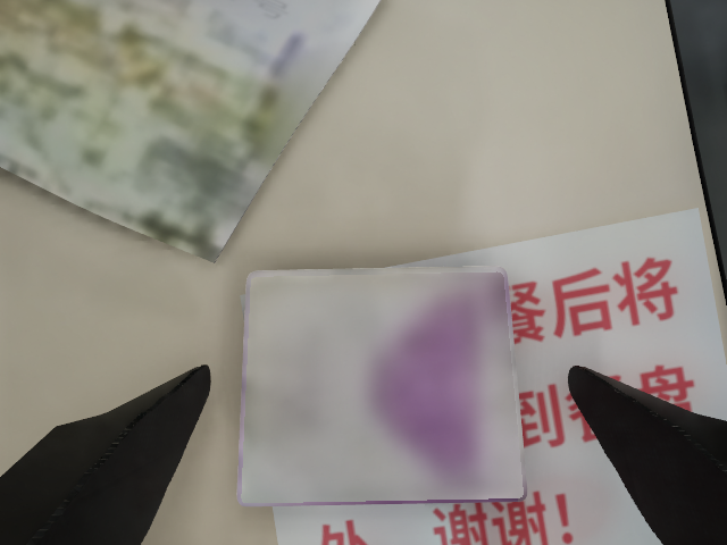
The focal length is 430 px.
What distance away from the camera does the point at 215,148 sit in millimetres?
123

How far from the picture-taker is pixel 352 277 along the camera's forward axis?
0.103 m

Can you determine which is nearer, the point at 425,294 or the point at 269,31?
the point at 425,294

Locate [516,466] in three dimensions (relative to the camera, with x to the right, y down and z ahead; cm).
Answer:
(3.6, 4.6, 10.3)

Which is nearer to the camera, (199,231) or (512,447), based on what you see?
(512,447)

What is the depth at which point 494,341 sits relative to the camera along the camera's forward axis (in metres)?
0.103

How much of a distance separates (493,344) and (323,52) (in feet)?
0.305

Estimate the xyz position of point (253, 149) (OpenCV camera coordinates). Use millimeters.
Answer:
(-31, -35, 124)

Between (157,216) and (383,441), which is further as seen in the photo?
(157,216)

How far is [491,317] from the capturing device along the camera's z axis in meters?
0.103

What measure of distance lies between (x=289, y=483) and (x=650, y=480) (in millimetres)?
74

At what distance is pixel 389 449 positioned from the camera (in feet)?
0.338

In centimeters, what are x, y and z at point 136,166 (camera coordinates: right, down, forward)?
(-6.4, -3.0, 12.2)

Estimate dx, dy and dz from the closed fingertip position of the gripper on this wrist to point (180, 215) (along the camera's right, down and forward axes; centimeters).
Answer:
(-5.9, -4.0, 1.2)

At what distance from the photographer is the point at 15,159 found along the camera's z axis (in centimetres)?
12.1

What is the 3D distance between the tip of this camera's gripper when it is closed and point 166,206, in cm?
7.6

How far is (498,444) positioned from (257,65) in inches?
4.68

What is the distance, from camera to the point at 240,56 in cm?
12.3

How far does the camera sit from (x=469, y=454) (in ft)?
0.338

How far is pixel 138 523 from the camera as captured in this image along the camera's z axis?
0.072 m

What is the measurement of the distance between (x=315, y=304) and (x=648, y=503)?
0.075 metres

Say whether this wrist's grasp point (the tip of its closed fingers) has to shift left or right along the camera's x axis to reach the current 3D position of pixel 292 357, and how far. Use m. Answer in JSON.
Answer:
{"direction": "left", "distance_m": 0.023}

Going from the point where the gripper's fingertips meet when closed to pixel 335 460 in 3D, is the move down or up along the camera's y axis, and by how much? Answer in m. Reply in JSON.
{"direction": "down", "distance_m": 0.021}
